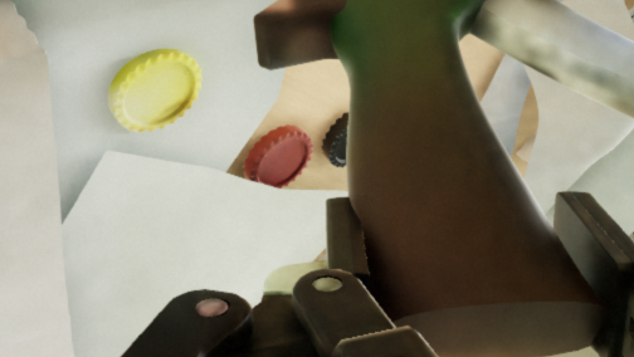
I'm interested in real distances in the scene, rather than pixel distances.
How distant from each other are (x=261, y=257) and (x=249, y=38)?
0.12 meters

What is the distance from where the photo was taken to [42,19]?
0.688ft

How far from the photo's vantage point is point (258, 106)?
0.926 feet

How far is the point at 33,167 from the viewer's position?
0.21m

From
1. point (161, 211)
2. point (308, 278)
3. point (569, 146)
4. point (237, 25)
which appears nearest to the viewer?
point (308, 278)

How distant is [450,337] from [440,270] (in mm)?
14

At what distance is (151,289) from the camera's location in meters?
0.30

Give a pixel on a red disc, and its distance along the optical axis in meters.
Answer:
(276,152), 0.315 meters

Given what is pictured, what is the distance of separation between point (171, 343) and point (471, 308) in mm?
54

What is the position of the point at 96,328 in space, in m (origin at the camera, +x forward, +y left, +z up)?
(0.299, 0.086, -0.059)

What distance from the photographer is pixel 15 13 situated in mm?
194

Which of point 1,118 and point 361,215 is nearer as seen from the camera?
point 361,215

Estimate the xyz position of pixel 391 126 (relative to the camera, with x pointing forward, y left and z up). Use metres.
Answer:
(0.166, -0.017, 0.012)

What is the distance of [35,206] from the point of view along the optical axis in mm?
217

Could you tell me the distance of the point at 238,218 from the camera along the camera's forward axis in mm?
313

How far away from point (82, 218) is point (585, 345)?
180mm

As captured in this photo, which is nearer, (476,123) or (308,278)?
(308,278)

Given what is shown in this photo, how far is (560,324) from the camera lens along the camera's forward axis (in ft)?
0.46

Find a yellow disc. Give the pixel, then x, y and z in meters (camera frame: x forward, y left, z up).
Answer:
(154, 73), at (0.242, 0.052, 0.034)
